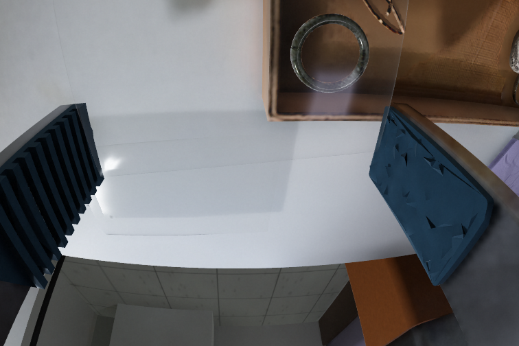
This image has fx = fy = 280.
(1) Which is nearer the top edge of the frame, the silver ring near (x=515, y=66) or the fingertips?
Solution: the silver ring near (x=515, y=66)
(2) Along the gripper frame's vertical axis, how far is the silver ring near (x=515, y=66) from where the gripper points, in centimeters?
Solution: up 3.0
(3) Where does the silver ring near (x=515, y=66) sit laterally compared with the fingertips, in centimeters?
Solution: right 12.1
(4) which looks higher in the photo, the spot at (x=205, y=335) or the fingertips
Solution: the fingertips
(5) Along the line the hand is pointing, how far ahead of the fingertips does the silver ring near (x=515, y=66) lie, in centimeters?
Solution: 1.8
